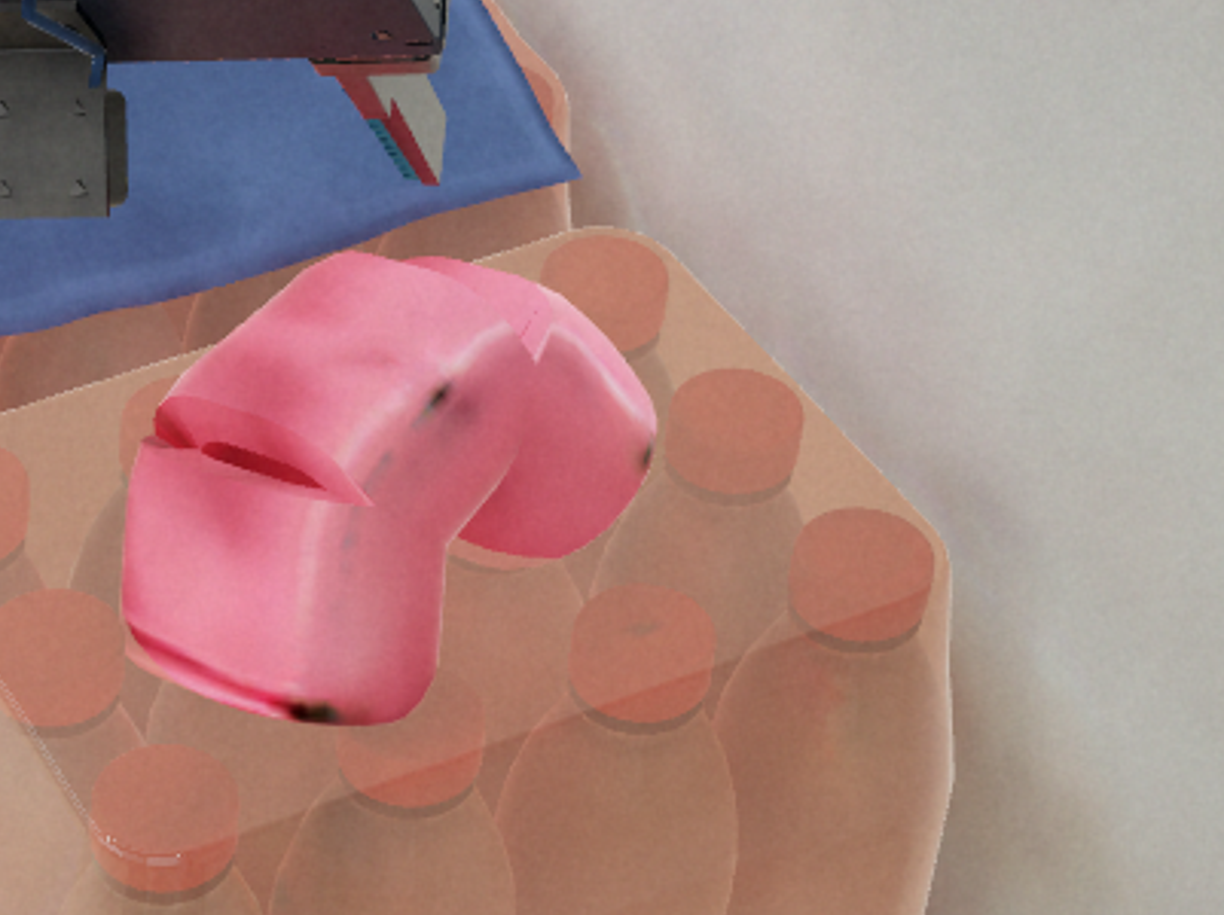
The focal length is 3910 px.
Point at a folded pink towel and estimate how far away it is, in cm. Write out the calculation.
Location: (282, 529)
Endpoints: (160, 667), (563, 295)
Size in the image = √((563 − 160)² + (667 − 295)²) = 548 px
Physical size ≈ 12.9 cm
Depth = focal length × physical size / size in the image = 3910 × 12.9 / 548 = 92.0 cm
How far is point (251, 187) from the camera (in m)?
1.03
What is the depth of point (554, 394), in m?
0.91
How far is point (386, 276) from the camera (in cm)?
91.2
